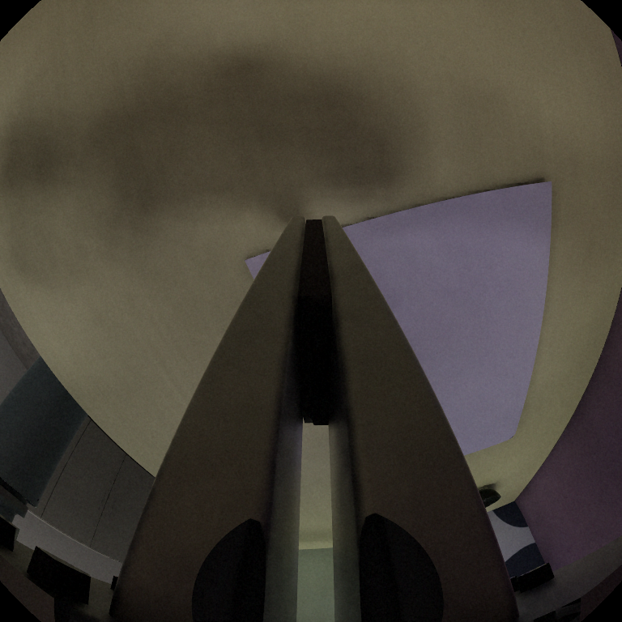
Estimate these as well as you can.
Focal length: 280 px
Depth of the spot at pixel x=471, y=266 from the viewer?
Options: 8 cm | 15 cm
-> 15 cm
Check which of the spot at pixel x=602, y=330 and the spot at pixel x=164, y=191 is farther from the camera.
Options: the spot at pixel x=164, y=191 | the spot at pixel x=602, y=330
-> the spot at pixel x=602, y=330
Is the spot at pixel x=477, y=468 in excess of 60 cm from the lens?
Options: Yes | No
-> No
Is the spot at pixel x=210, y=35 nearer than 6 cm to the camera or not?
Options: No | Yes
-> No
The spot at pixel x=74, y=97 is how far from the camera?
Options: 10 cm | 5 cm
-> 10 cm
